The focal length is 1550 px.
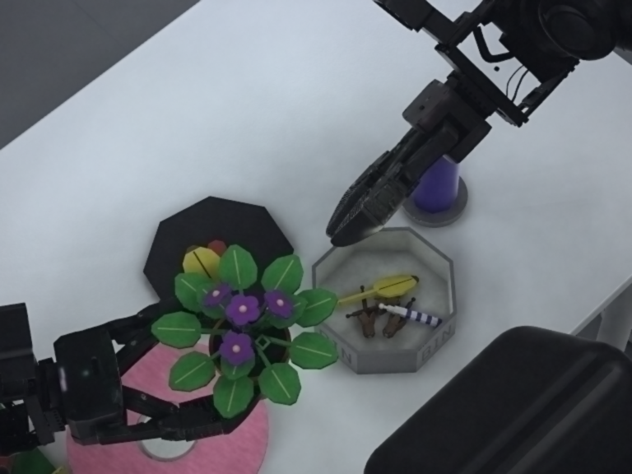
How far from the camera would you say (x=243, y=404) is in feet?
3.996

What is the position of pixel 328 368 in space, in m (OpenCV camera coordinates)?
(0.013, 0.135, 1.601)

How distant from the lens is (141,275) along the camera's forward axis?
5.456 feet

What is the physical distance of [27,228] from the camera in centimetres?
169.7

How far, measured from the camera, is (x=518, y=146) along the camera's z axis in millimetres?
1729

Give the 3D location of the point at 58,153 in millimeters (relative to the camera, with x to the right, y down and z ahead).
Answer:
(-290, -94, 1744)

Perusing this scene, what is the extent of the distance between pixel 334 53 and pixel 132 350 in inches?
24.83

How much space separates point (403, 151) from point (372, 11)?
48.3cm

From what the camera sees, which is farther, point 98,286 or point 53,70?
point 53,70

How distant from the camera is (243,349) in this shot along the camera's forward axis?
121.3 cm

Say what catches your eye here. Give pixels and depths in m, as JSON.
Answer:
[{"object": "striped stick", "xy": [418, 316], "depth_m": 1.605}, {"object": "leaf", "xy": [383, 288], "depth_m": 1.622}, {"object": "potted plant", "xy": [236, 350], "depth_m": 1.212}]

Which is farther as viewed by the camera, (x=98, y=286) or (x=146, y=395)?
(x=98, y=286)

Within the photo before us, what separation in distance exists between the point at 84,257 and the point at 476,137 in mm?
509

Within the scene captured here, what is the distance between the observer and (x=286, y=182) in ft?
5.629

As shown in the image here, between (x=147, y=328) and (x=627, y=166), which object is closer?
(x=147, y=328)

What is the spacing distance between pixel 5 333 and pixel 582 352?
1.624 ft

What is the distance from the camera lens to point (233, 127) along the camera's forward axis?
175.4 centimetres

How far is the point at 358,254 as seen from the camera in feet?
5.449
